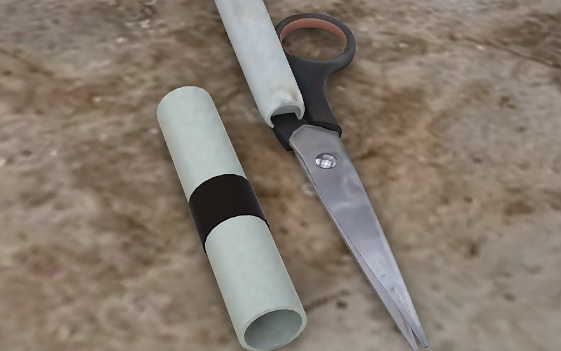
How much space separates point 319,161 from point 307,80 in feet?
0.123

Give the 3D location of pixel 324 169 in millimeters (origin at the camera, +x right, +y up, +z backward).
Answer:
(13, 2, -289)

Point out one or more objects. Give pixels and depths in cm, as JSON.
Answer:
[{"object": "short grey tube", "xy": [246, 278], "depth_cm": 24.1}]

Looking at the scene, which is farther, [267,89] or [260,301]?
[267,89]

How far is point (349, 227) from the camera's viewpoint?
274mm

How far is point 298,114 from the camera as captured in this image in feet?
1.000

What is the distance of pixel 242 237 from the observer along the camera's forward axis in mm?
249

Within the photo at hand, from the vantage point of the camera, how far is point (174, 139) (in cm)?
28.1

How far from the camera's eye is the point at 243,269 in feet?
0.796

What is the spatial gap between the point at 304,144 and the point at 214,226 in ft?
0.178

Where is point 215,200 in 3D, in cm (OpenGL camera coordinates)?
(-1.7, -0.7, -25.8)

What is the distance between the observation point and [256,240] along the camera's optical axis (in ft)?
0.817

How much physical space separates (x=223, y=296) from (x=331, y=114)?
0.272ft

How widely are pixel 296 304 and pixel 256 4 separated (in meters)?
0.125

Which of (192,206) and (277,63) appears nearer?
(192,206)

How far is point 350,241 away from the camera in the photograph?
27.2 centimetres

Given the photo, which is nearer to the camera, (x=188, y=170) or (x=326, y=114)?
(x=188, y=170)

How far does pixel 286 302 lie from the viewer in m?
0.236
